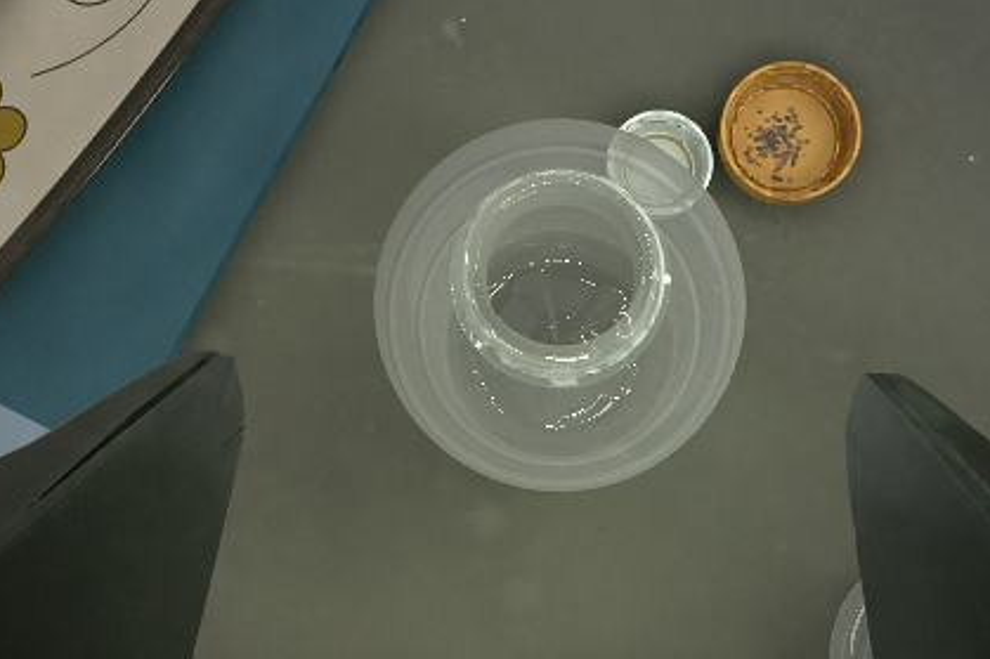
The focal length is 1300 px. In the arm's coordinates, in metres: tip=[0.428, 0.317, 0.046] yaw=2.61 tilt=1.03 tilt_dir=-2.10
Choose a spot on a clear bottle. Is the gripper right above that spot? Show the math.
Clear bottle: at (598, 277)
Going straight down, the gripper lands at: (547, 363)
Error right in the picture ≈ 0.012 m
Error up in the picture ≈ 0.034 m
Picture right, in the arm's axes = (cos(yaw), sin(yaw)) = (cos(2.61), sin(2.61)) = (-0.862, 0.507)
Picture up, in the arm's axes = (-sin(yaw), cos(yaw)) = (-0.507, -0.862)
Move = error right * picture right + error up * picture up = 0.012 * (-0.862, 0.507) + 0.034 * (-0.507, -0.862) = (-0.028, -0.023) m
Target = tip + move = (0.428, 0.317) + (-0.028, -0.023) = (0.400, 0.294) m
Length of the move = sqrt((-0.028)^2 + (-0.023)^2) = 0.036 m
Lined up (within 0.02 m)? 0.036 >= 0.02, so no
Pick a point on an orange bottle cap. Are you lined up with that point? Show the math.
Orange bottle cap: at (766, 126)
Going straight down, the gripper lands at: (547, 363)
Error right in the picture ≈ 0.061 m
Error up in the picture ≈ 0.080 m
Picture right, in the arm's axes = (cos(yaw), sin(yaw)) = (cos(2.61), sin(2.61)) = (-0.862, 0.507)
Picture up, in the arm's axes = (-sin(yaw), cos(yaw)) = (-0.507, -0.862)
Move = error right * picture right + error up * picture up = 0.061 * (-0.862, 0.507) + 0.080 * (-0.507, -0.862) = (-0.093, -0.038) m
Target = tip + move = (0.428, 0.317) + (-0.093, -0.038) = (0.335, 0.279) m
Length of the move = sqrt((-0.093)^2 + (-0.038)^2) = 0.100 m
Lined up (within 0.02 m)? 0.100 >= 0.02, so no
